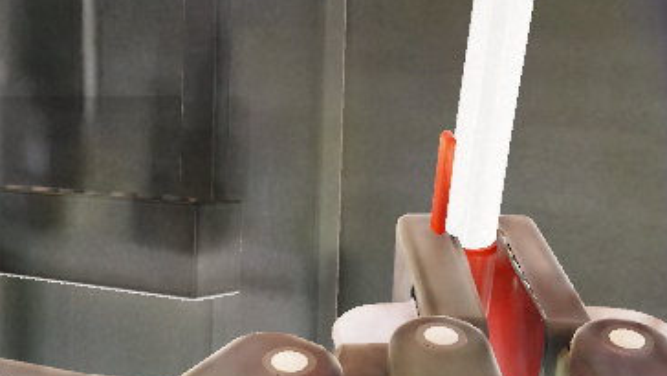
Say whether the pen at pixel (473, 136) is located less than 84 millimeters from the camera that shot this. no
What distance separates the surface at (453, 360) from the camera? 115 millimeters
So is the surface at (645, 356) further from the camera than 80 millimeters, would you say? yes
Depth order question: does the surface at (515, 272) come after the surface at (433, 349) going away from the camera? yes
